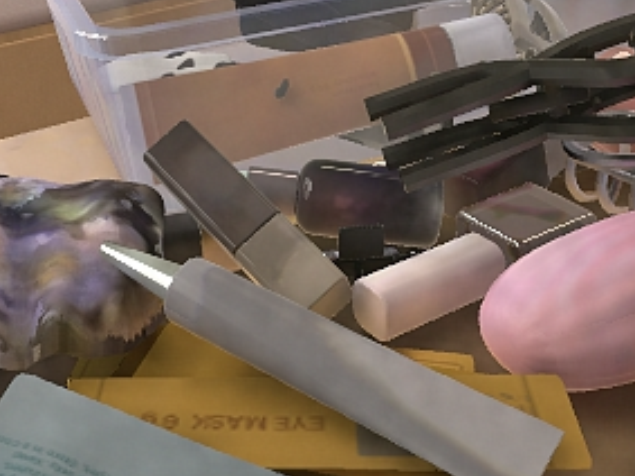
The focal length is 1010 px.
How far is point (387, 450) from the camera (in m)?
0.226
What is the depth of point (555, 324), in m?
0.246
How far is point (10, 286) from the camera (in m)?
0.270
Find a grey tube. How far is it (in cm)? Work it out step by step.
Location: (337, 378)
Edges: (99, 250), (542, 472)
Apparent span = sqrt((542 - 99)^2 + (472 - 250)^2) = 496 px
Actual span: about 12.1 cm
Depth = focal length * actual span / apparent span = 1010 * 12.1 / 496 = 24.6 cm
